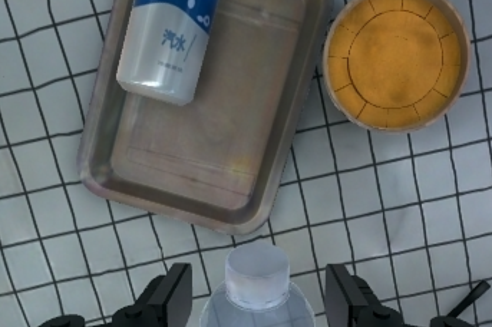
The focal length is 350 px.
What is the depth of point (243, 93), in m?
0.33
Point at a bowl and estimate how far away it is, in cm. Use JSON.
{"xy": [453, 17], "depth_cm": 27.7}
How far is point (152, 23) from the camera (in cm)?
26.0
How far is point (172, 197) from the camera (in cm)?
33.7
